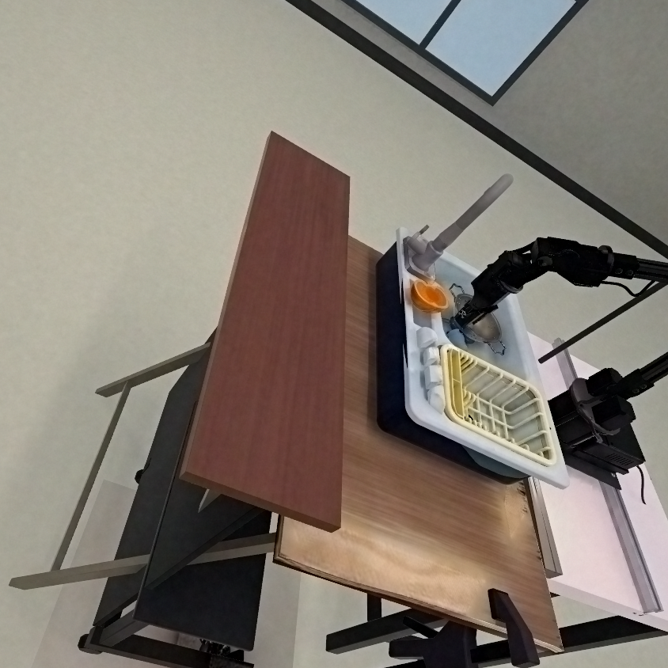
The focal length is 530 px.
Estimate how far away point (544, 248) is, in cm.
70.8
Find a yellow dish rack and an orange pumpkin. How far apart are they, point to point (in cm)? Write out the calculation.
Yellow dish rack: at (460, 405), depth ≈ 68.4 cm
Orange pumpkin: at (436, 296), depth ≈ 76.4 cm
Offset across the image ≈ 14.5 cm
Depth offset = 76.4 − 68.4 = 8.0 cm
Straight-line distance = √(offset across the image² + depth offset²) = √(14.5² + 8.0²) = 16.6 cm
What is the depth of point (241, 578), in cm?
88.2
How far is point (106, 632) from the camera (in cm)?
93.7
